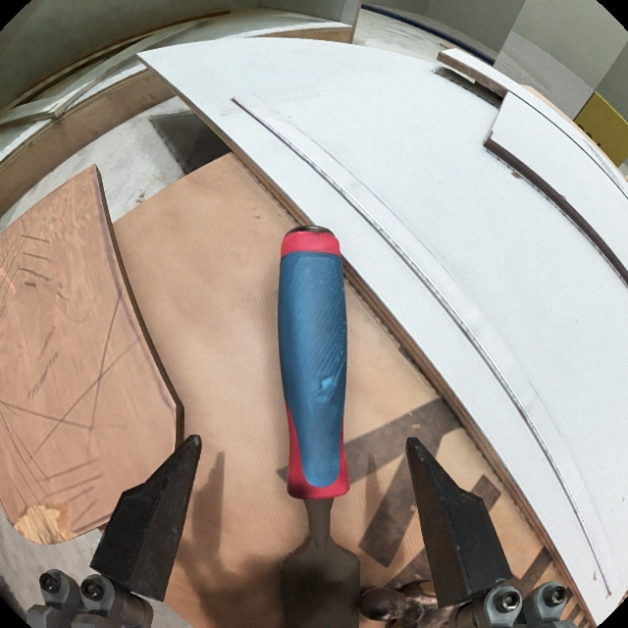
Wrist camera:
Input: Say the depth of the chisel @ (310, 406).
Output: 4.8 inches
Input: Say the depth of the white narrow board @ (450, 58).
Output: 11.9 inches
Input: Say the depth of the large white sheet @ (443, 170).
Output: 8.5 inches
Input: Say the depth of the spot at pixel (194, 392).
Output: 5.6 inches
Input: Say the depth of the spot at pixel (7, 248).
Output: 5.5 inches
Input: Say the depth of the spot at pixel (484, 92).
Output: 13.6 inches
